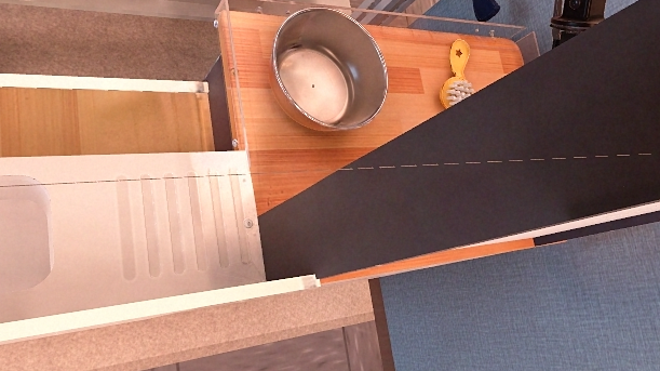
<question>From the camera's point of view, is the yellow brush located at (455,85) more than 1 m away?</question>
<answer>no</answer>
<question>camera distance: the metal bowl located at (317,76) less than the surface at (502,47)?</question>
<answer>yes</answer>
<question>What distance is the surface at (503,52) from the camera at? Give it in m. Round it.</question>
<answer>0.68 m</answer>
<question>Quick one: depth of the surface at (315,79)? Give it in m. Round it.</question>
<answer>0.54 m</answer>
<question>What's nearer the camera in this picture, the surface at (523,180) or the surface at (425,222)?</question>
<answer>the surface at (523,180)</answer>
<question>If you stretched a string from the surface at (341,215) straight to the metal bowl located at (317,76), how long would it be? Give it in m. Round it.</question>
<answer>0.25 m</answer>
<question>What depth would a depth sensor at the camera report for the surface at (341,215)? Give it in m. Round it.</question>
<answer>0.34 m</answer>
